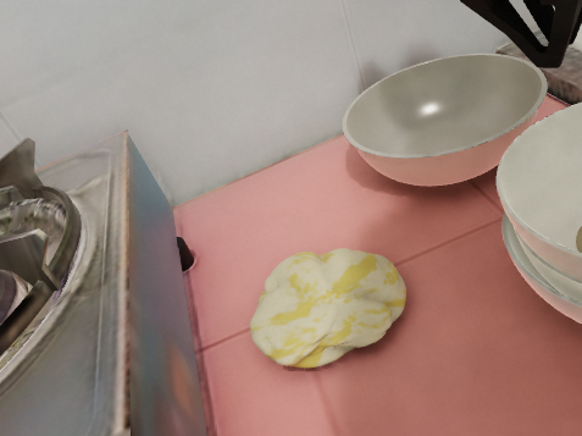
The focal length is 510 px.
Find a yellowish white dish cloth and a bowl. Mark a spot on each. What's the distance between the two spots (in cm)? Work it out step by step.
Yellowish white dish cloth: pixel (287, 325), depth: about 31.1 cm
Bowl: pixel (478, 106), depth: about 44.6 cm
Offset across the image: about 23.8 cm
Depth offset = 44.6 - 31.1 = 13.5 cm
Total distance = sqrt(offset across the image^2 + depth offset^2) = sqrt(23.8^2 + 13.5^2) = 27.4 cm
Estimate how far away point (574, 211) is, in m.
0.282
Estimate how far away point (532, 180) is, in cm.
27.8
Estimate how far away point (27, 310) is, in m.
0.249
